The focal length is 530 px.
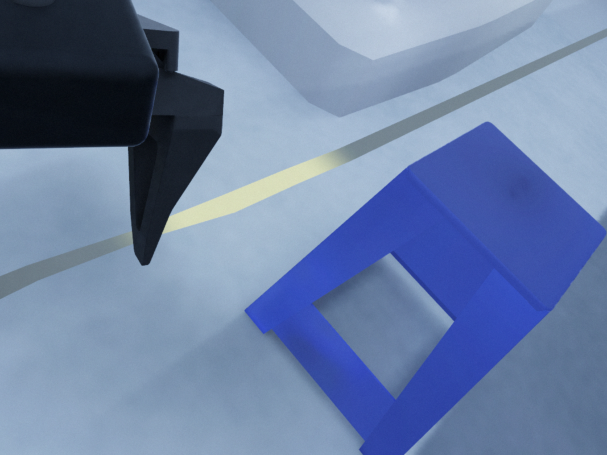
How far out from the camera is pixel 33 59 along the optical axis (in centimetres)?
9.2

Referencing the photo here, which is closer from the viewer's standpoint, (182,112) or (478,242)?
(182,112)

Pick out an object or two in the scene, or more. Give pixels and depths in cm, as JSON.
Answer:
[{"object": "blue stool", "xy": [497, 239], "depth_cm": 68.4}]

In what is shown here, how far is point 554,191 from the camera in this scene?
0.814 meters

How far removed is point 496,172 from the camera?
779mm

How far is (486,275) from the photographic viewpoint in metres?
0.679

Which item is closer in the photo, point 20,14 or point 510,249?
point 20,14

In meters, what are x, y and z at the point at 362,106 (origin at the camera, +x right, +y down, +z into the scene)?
(0.172, -0.354, 1.538)

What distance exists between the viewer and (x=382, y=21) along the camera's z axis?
1.389 metres

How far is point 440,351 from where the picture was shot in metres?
0.759

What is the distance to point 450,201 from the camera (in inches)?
27.28

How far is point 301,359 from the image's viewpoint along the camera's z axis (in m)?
0.947

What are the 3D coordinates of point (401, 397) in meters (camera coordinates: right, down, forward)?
(0.155, 0.270, 0.831)

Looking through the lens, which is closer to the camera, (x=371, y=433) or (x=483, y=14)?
(x=371, y=433)

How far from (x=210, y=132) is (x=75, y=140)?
0.091 meters

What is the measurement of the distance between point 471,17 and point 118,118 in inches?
68.83

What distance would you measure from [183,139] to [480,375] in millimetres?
655

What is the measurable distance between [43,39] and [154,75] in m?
0.019
